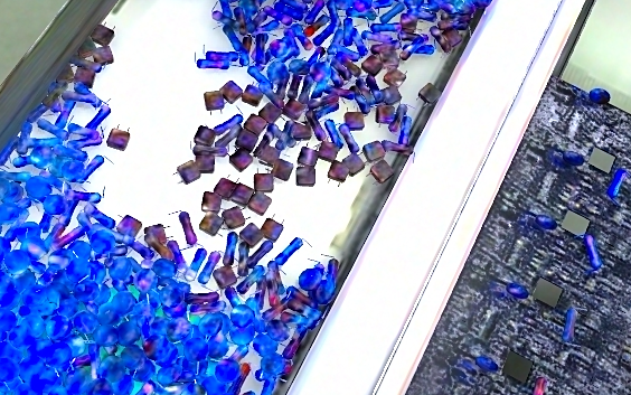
the spot at pixel 557,18 camera distance: 54.5 centimeters
viewer distance to the spot at pixel 110,197: 47.4 centimeters
depth of the spot at pixel 215,219: 47.2 centimeters
the spot at pixel 13,246 depth: 45.9 centimeters
distance from the spot at pixel 557,18 to the spot at pixel 77,357: 32.5 centimeters
the spot at pixel 375,57 distance to camera: 51.7 centimeters
camera depth of the spot at pixel 77,357: 43.5 centimeters
